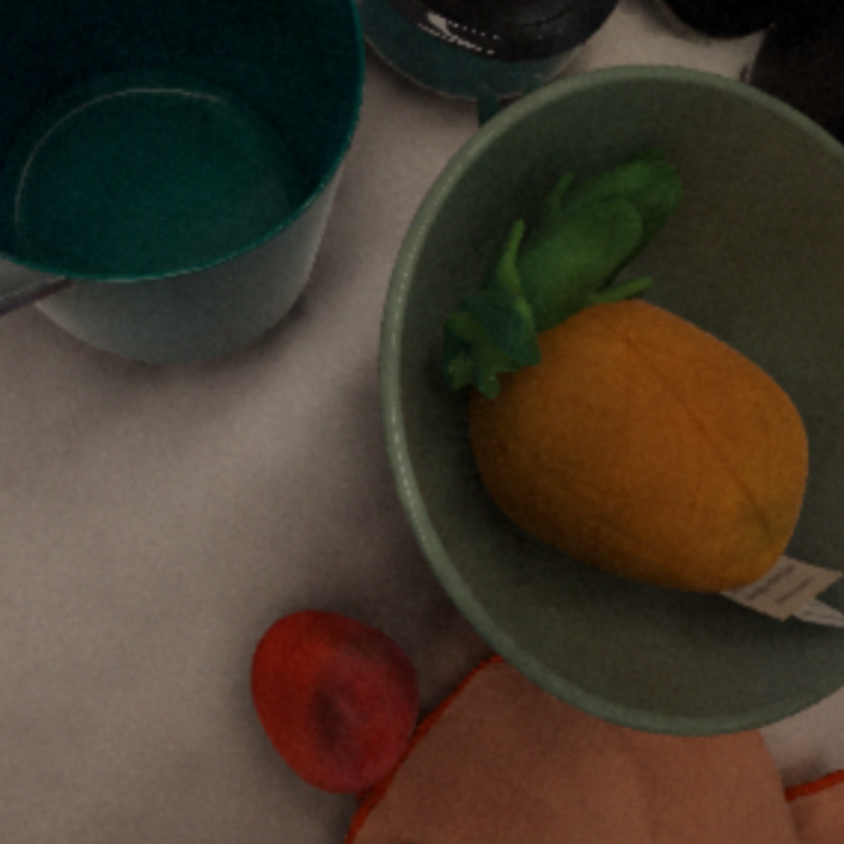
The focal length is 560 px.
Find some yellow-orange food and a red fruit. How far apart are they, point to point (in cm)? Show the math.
Yellow-orange food: pixel (619, 432), depth ≈ 14.3 cm
Red fruit: pixel (331, 720), depth ≈ 15.3 cm
Difference across the image ≈ 10.7 cm
Depth difference = 15.3 - 14.3 = 1.0 cm
Total distance = √(difference across the image² + depth difference²) = √(10.7² + 1.0²) = 10.7 cm
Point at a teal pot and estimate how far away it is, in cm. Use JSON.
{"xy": [10, 22], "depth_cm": 16.2}
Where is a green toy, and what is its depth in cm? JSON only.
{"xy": [625, 221], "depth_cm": 14.0}
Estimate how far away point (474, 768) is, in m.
0.192
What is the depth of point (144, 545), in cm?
19.3
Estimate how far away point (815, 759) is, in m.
0.242
